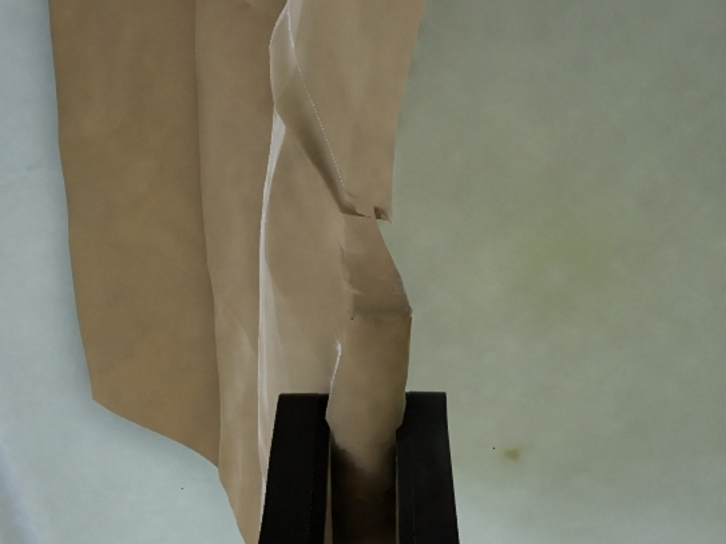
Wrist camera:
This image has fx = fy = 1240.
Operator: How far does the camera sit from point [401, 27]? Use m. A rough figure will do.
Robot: 0.14 metres
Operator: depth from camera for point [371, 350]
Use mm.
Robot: 145 millimetres
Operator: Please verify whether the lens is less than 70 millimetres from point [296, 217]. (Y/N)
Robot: N
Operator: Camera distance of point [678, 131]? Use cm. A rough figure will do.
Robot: 28 centimetres
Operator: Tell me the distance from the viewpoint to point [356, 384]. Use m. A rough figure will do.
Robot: 0.14 metres
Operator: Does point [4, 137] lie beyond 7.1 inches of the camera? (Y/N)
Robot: Y
